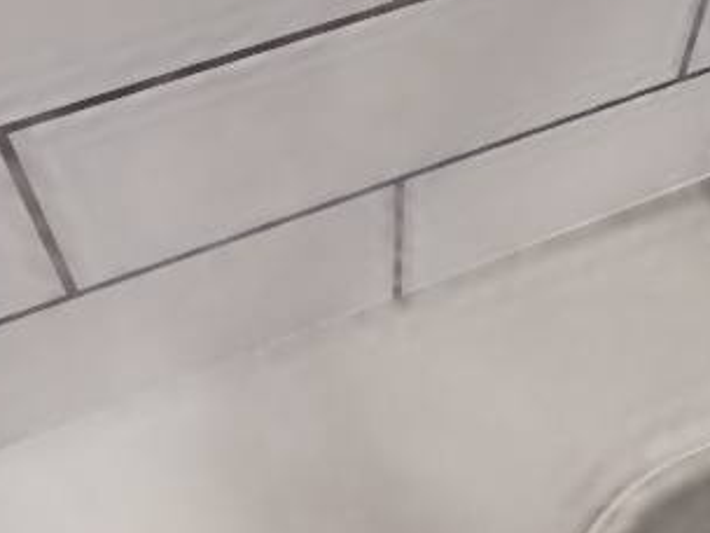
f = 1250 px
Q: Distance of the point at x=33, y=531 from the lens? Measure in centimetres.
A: 19.6
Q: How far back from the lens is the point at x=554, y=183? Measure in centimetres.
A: 20.6
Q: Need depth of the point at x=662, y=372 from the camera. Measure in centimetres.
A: 20.8
